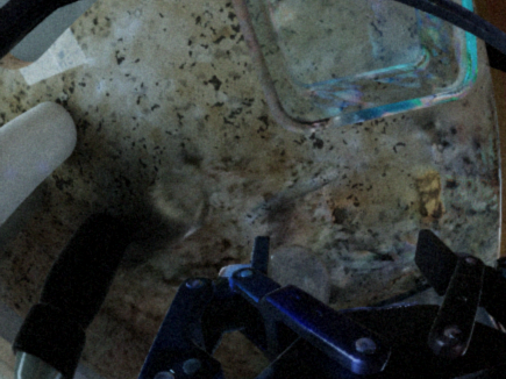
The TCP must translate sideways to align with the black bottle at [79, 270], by 23.8 centimeters left.
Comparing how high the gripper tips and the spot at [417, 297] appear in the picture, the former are higher.
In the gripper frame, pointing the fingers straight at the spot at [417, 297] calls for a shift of 15.2 centimeters right and 17.7 centimeters down.
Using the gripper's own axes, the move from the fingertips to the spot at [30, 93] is 31.0 centimeters left, 11.9 centimeters up and 10.9 centimeters forward.
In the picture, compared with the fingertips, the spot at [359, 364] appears lower.
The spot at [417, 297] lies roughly 29.6 centimeters from the fingertips.
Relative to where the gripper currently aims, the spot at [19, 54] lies 36.8 centimeters left and 18.3 centimeters up.
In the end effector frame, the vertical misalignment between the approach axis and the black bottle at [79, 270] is 6.3 centimeters down.
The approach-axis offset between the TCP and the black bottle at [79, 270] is 6.5 centimeters.
